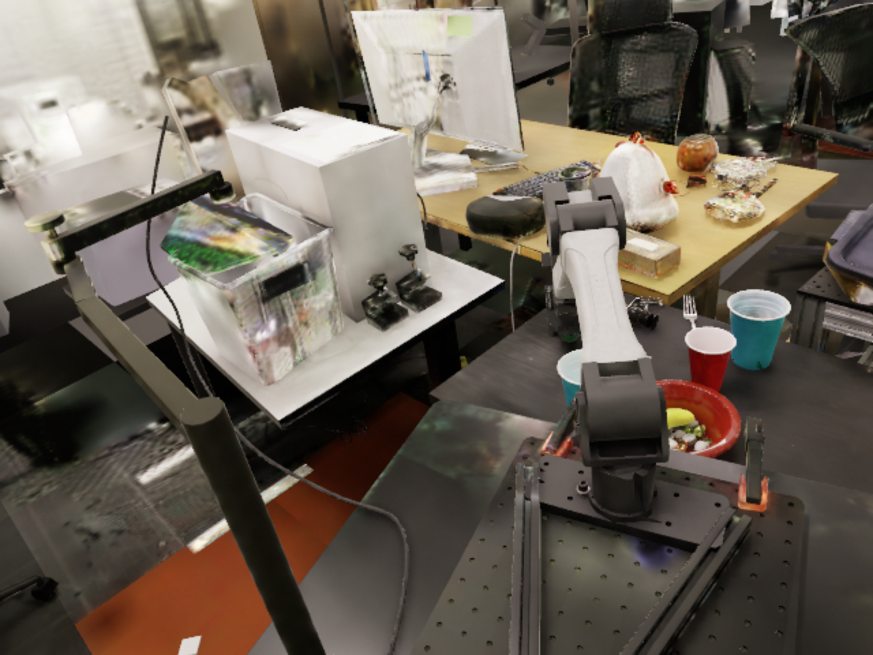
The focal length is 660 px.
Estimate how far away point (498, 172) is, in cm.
208.2
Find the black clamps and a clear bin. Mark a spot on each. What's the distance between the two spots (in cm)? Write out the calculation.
Black clamps: at (382, 315), depth ~ 160.9 cm
Clear bin: at (289, 300), depth ~ 145.7 cm
Gap across the image ~ 19.4 cm
Depth gap = 160.9 - 145.7 = 15.2 cm
Straight-line distance = sqrt(gap across the image**2 + depth gap**2) = sqrt(19.4**2 + 15.2**2) = 24.6 cm
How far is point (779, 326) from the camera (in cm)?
110.1
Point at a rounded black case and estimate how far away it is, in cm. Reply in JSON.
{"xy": [499, 217], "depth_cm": 163.8}
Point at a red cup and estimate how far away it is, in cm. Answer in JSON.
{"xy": [708, 360], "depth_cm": 107.1}
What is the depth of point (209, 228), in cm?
153.0
